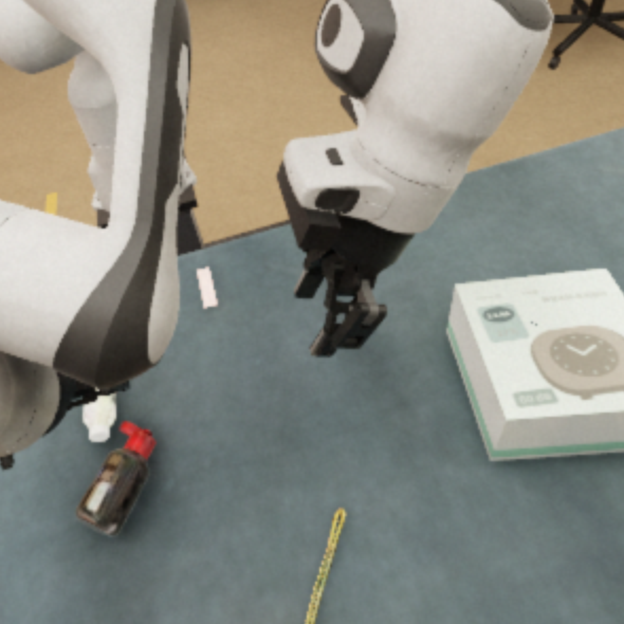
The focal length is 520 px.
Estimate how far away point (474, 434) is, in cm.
55.8
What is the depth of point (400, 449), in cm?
55.8
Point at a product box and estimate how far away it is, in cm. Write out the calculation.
Pixel: (572, 343)
Opposite edges: (561, 273), (580, 454)
Size in the image = √((580 - 561)² + (454 - 273)²) = 182 px
True size ≈ 18.5 cm
Depth = focal length · true size / size in the image = 520 · 18.5 / 182 = 52.9 cm
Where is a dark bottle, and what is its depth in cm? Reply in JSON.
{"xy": [123, 491], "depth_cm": 52.7}
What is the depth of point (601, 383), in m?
0.484
